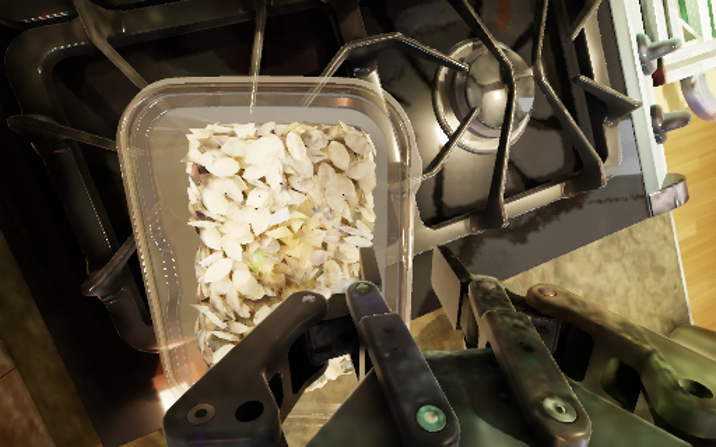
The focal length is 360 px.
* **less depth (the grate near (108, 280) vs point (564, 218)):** The grate near (108, 280)
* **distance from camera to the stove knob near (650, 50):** 0.375 m
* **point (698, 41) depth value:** 0.476 m
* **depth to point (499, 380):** 0.087 m
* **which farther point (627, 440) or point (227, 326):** Point (227, 326)
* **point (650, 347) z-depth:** 0.094 m
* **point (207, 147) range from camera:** 0.184 m
